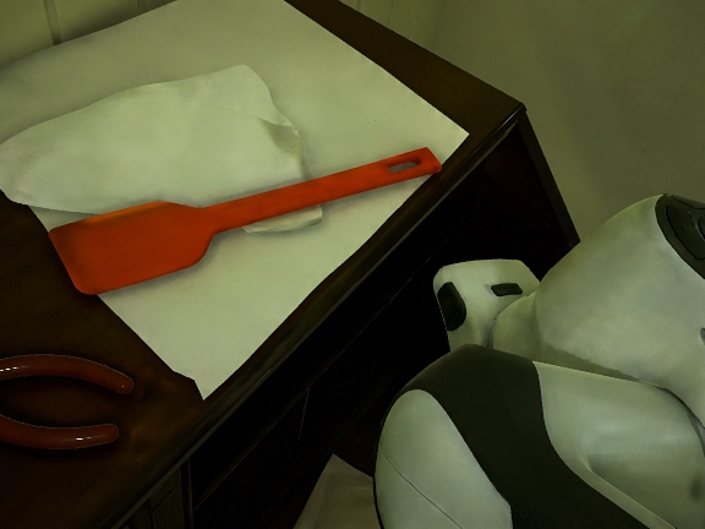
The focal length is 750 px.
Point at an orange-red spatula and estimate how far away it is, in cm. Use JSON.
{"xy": [187, 232], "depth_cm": 45.2}
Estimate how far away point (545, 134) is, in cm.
117.0
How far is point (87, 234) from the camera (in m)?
0.436
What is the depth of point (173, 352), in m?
0.407
